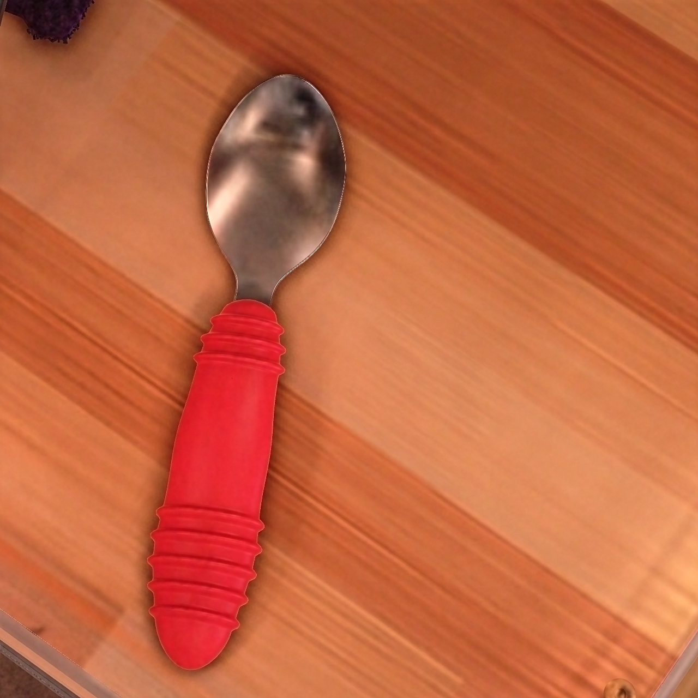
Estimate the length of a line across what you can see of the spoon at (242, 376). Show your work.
True span ≈ 13.6 cm
Endpoints: (194, 669), (293, 74)
Span in pixels = √((293 − 194)² + (669 − 74)²) = 603 px
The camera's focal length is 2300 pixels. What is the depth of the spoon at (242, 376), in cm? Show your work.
Depth = focal length × true span / span in pixels = 2300 × 13.6 / 603 = 51.9 cm
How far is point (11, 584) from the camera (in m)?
0.50
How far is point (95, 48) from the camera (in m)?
0.54
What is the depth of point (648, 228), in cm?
52.2
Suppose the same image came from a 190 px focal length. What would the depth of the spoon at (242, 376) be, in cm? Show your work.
Depth = focal length × true span / span in pixels = 190 × 13.6 / 603 = 4.3 cm
